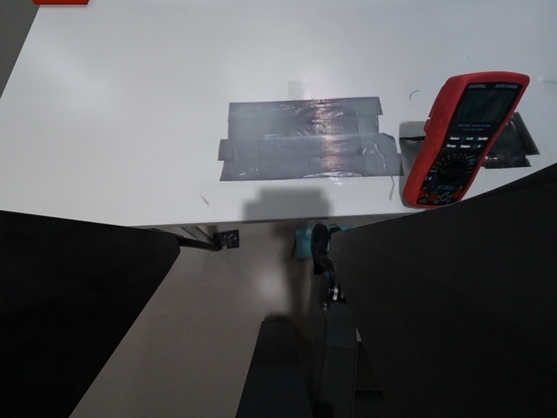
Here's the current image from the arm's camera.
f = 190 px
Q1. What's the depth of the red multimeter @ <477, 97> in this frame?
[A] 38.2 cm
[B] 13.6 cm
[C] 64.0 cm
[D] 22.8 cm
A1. D

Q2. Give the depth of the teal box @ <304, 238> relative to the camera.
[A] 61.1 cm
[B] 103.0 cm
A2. B

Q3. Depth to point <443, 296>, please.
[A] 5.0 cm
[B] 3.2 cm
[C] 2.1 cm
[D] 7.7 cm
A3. B

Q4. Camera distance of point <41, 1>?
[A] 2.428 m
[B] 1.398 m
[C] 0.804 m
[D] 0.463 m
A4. D

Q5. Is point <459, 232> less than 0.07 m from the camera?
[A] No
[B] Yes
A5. B

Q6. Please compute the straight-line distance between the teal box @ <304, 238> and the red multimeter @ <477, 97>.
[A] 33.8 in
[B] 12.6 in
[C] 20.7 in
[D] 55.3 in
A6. A

